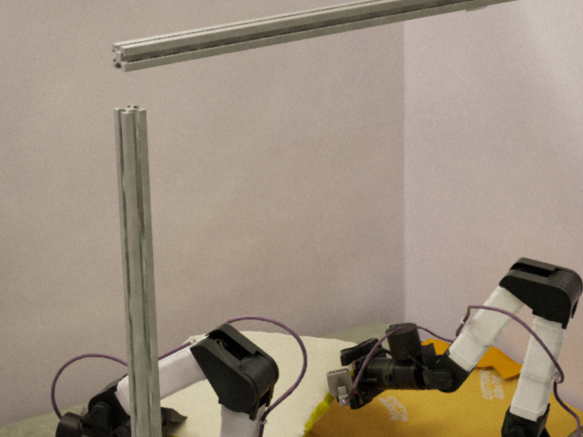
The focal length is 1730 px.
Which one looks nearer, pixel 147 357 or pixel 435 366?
pixel 147 357

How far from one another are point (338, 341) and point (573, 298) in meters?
0.56

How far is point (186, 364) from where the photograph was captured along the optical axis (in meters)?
2.63

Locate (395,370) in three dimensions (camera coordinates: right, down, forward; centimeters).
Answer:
(18.5, 27.0, 307.9)

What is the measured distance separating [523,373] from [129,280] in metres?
1.05

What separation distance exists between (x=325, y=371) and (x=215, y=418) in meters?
0.30

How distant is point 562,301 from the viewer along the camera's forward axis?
288.7 cm

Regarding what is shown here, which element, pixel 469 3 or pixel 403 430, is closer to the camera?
pixel 469 3

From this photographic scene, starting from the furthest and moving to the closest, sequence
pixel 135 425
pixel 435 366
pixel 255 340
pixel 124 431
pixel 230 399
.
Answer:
1. pixel 255 340
2. pixel 435 366
3. pixel 124 431
4. pixel 230 399
5. pixel 135 425

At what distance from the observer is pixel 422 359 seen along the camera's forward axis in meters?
3.04

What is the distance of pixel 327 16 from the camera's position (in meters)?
2.19

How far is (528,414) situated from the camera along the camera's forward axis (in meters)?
2.99

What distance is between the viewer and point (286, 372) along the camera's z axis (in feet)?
10.16

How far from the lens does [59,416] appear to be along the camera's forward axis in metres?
2.88

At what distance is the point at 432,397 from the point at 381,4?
1347 millimetres

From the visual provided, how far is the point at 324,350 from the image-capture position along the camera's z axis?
3230mm

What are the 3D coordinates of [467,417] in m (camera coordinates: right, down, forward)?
(0.337, 0.382, 3.330)

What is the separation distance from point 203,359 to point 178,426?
344 millimetres

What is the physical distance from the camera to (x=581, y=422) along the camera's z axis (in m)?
3.31

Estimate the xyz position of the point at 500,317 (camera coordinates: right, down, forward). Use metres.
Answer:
(0.357, 0.169, 2.964)

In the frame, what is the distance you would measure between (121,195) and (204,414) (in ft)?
2.93

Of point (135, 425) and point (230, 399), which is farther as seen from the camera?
point (230, 399)

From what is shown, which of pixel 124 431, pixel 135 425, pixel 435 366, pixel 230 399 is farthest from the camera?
pixel 435 366
